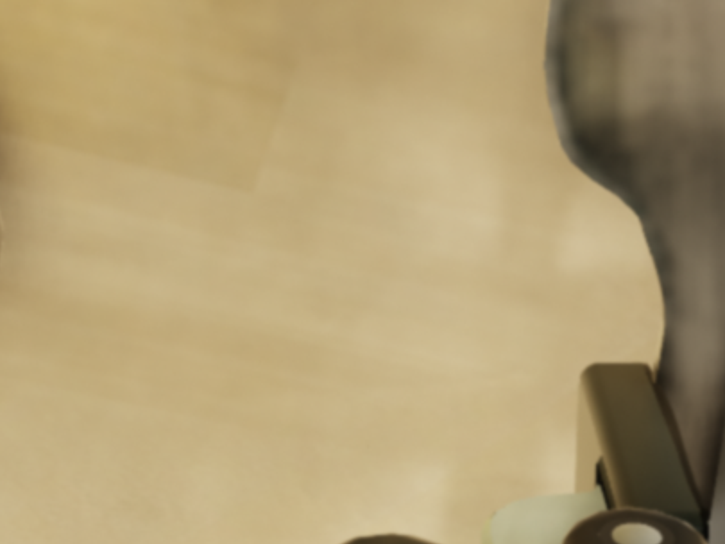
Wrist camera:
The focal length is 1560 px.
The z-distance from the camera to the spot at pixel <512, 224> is 19 centimetres.
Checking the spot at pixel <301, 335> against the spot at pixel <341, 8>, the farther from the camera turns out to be the spot at pixel <301, 335>.
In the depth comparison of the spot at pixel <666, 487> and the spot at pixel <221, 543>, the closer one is the spot at pixel <666, 487>.
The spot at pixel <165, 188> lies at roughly 19 centimetres from the camera.
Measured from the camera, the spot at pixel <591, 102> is 14 centimetres away.
